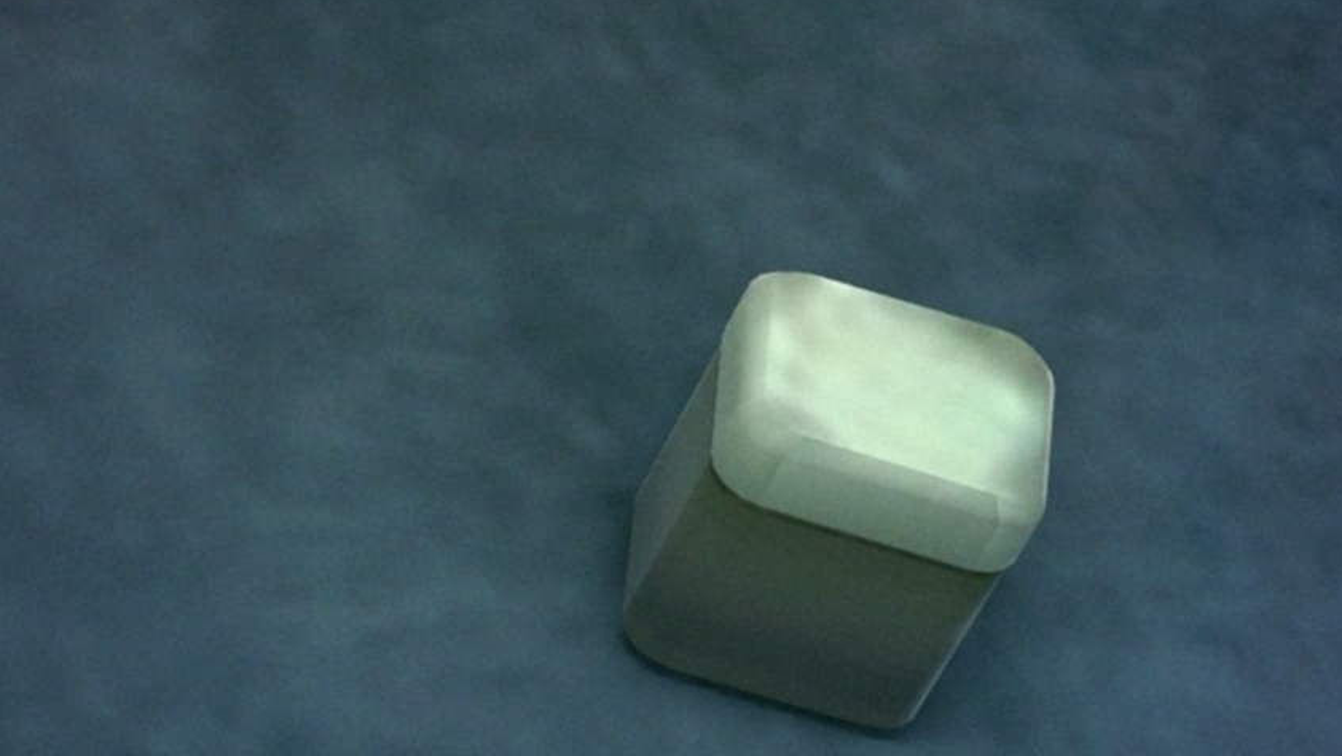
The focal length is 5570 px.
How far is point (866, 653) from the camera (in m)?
0.520
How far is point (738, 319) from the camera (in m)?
0.517
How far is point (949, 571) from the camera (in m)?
0.513
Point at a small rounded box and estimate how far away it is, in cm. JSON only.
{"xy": [804, 452], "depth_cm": 50.3}
